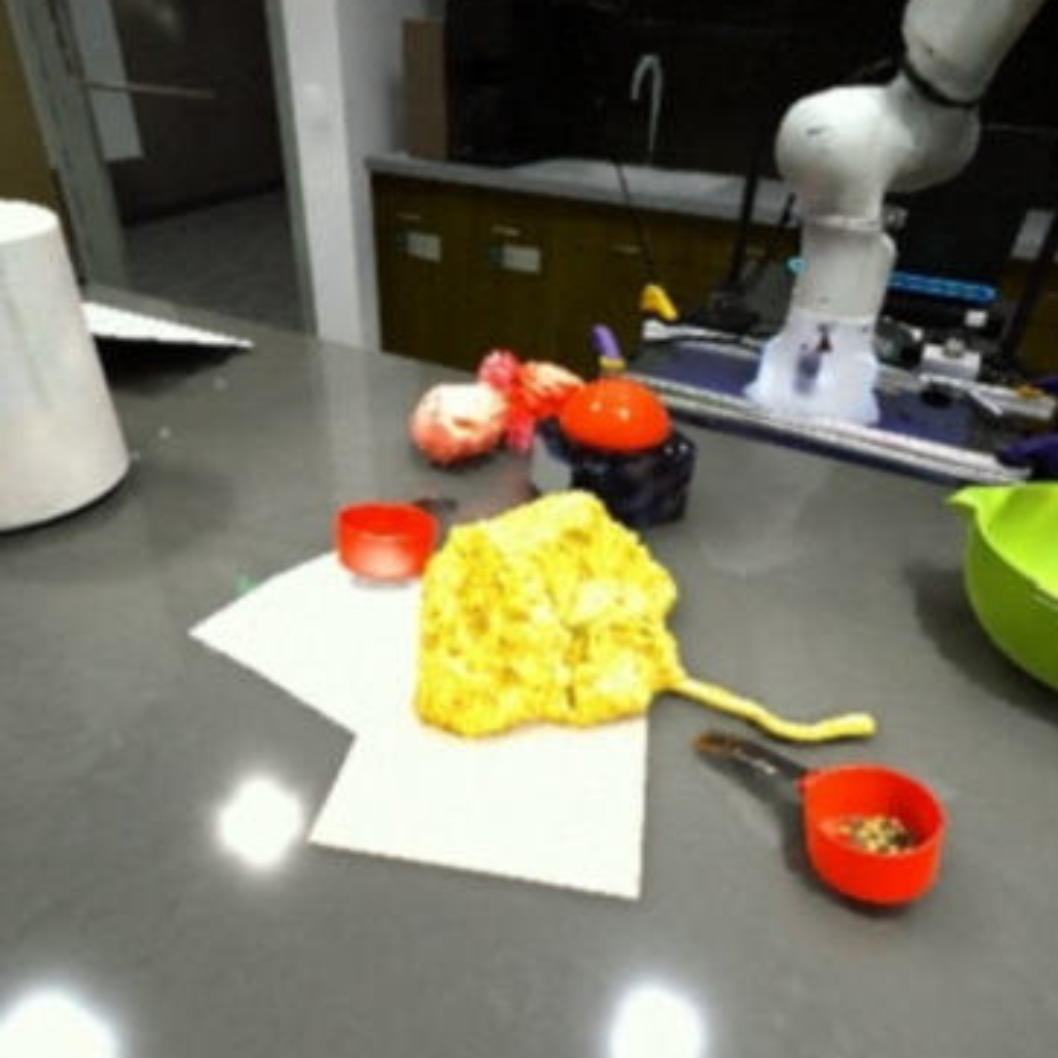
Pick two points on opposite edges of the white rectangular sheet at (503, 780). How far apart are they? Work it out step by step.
Real size ~ 16.6 cm
Endpoints: (350, 754), (643, 804)
Apparent size = sqrt((643 - 350)**2 + (804 - 754)**2) = 297 px
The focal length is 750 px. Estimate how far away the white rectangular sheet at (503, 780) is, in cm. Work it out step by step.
Depth = focal length * real size / apparent size = 750 * 16.6 / 297 = 41.9 cm
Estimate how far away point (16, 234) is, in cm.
51.9
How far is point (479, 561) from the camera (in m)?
0.469
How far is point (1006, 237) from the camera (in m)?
1.389
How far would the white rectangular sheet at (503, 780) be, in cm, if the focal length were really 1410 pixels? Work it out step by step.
Depth = focal length * real size / apparent size = 1410 * 16.6 / 297 = 78.8 cm
